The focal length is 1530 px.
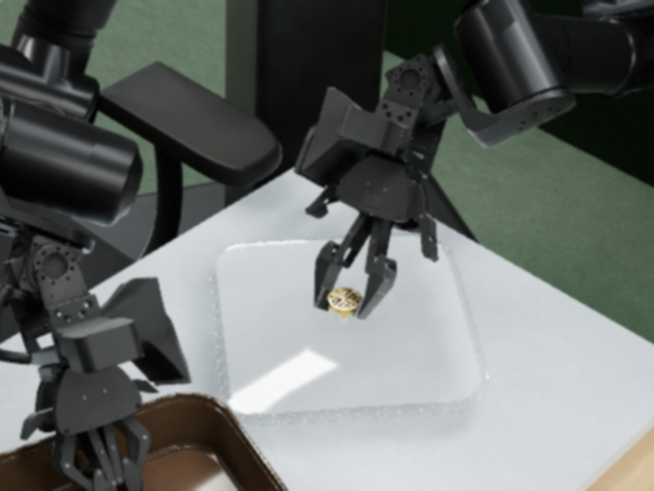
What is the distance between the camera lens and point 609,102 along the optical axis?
269.9 centimetres

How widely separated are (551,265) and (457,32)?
45.77 inches

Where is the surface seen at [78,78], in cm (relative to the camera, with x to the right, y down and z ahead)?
(-23.8, -16.0, 147.0)

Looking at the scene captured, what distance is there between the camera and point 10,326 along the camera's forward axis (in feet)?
5.64

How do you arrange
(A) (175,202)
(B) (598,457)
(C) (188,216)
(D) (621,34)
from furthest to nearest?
(C) (188,216) → (A) (175,202) → (D) (621,34) → (B) (598,457)

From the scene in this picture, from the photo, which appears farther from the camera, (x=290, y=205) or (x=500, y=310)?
(x=290, y=205)

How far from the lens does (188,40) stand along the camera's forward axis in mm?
3062

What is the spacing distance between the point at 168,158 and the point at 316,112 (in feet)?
0.62

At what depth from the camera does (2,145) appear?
1.19m

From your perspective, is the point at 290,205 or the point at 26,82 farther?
the point at 290,205

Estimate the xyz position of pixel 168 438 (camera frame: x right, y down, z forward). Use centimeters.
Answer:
(-14.0, 17.0, 135.5)

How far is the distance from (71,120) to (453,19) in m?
1.75

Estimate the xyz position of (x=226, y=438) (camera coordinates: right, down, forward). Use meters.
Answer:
(-0.087, 0.167, 1.331)

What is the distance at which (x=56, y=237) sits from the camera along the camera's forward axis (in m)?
1.21

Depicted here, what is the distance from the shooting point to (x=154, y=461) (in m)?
1.35

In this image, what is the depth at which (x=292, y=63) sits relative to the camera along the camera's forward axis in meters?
1.78

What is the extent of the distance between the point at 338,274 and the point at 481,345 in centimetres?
16.3

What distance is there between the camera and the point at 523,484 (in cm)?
138.3

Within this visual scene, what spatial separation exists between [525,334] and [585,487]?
19.6 cm

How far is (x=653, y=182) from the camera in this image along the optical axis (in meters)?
2.73

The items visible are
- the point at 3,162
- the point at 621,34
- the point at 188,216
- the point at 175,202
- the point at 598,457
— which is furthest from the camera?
the point at 188,216

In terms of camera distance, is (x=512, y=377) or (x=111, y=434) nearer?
(x=111, y=434)

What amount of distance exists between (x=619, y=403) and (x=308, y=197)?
431mm
